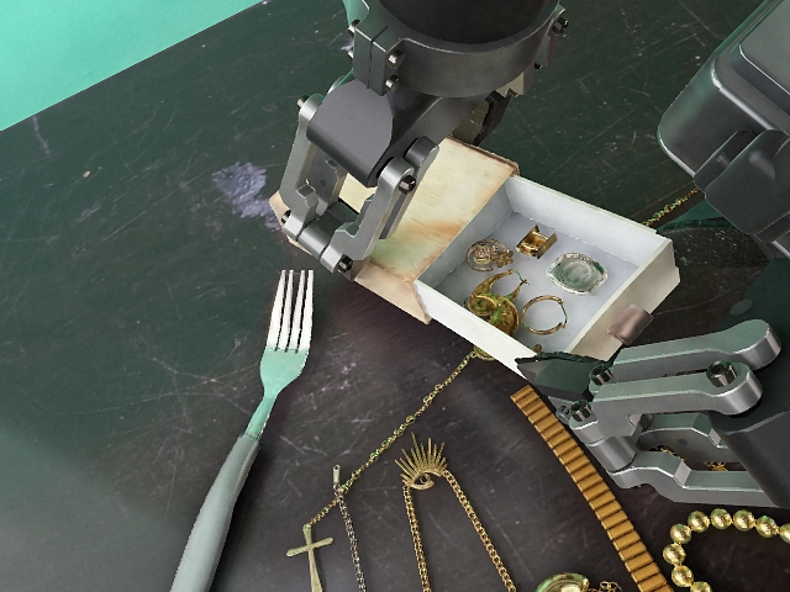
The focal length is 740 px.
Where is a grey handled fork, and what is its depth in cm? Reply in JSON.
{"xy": [201, 565], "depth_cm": 28.7}
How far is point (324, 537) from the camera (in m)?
0.290
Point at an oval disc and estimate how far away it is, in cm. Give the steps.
Position in the image: (577, 269)
Edge pixels: (561, 289), (592, 258)
Apparent span = sqrt((592 - 561)**2 + (289 - 258)**2) = 44 px
Actual span ~ 1.8 cm
Distance from the camera = focal length * actual span / apparent span = 740 * 1.8 / 44 = 30.3 cm
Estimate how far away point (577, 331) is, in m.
0.272
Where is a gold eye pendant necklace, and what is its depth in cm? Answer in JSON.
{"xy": [422, 468], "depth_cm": 29.5}
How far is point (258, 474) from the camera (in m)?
0.312
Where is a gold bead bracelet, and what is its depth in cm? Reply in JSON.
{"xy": [721, 519], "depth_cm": 25.3}
